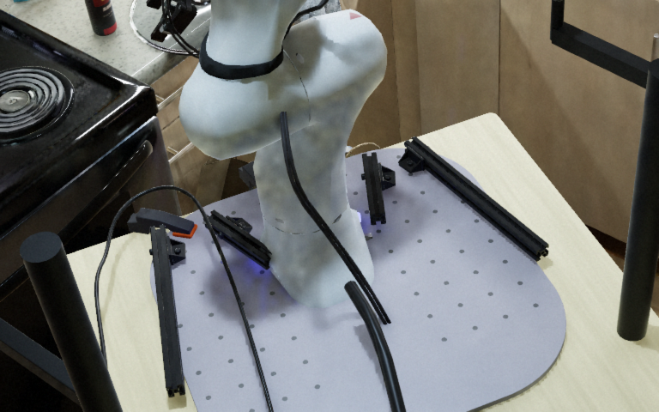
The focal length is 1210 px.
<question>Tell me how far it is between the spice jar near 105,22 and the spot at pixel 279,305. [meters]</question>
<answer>0.8 meters.</answer>
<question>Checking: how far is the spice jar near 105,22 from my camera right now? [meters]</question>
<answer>2.0 meters.</answer>
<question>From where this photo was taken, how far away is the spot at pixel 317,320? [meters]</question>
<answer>1.5 meters.</answer>
